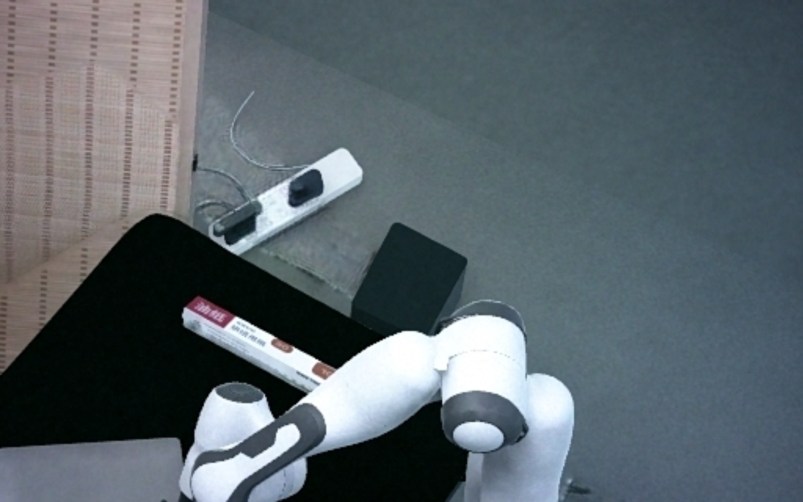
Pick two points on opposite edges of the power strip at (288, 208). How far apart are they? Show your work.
Actual span ≈ 8.6 cm
Edge pixels: (275, 186), (296, 220)
Span in the image = sqrt((296 - 275)^2 + (220 - 186)^2) = 40 px
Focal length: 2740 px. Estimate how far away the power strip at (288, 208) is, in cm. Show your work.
Depth = focal length * actual span / span in the image = 2740 * 8.6 / 40 = 589.1 cm
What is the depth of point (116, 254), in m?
4.560
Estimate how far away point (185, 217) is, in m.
4.661
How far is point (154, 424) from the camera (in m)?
4.360
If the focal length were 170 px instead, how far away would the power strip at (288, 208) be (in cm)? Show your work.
Depth = focal length * actual span / span in the image = 170 * 8.6 / 40 = 36.5 cm
